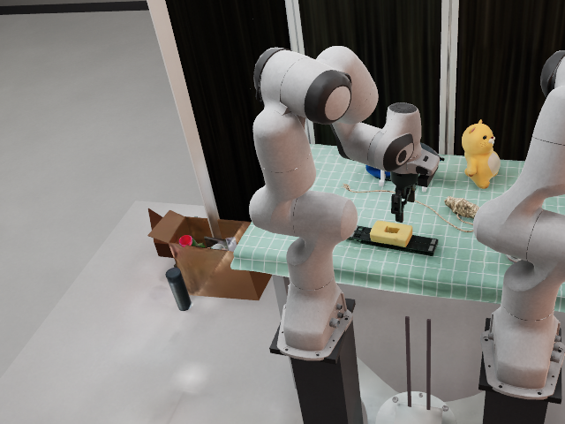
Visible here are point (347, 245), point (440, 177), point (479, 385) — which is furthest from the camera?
point (440, 177)

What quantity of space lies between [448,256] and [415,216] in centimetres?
19.8

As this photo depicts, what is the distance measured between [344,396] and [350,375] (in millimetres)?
71

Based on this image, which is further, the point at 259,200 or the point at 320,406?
the point at 320,406

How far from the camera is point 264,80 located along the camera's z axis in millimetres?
1233

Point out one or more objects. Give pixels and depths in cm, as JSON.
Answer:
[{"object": "yellow sponge", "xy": [395, 231], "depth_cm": 182.0}, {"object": "long black slab", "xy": [424, 246], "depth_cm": 177.8}]

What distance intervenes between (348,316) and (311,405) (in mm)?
353

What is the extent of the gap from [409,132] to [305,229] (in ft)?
1.240

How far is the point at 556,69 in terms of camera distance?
1.245m

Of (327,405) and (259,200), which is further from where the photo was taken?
(327,405)

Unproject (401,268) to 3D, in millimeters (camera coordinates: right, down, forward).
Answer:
(330, 156, 1746)

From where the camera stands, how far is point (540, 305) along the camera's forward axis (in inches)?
51.91

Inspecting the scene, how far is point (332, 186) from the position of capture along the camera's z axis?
2090 millimetres

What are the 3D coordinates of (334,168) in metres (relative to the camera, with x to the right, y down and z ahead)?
(0.179, -0.151, 2.177)

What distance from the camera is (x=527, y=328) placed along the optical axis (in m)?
1.361

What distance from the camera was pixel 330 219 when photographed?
1.361 meters

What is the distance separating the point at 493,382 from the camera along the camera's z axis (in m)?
1.396

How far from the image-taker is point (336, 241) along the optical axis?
1.399m
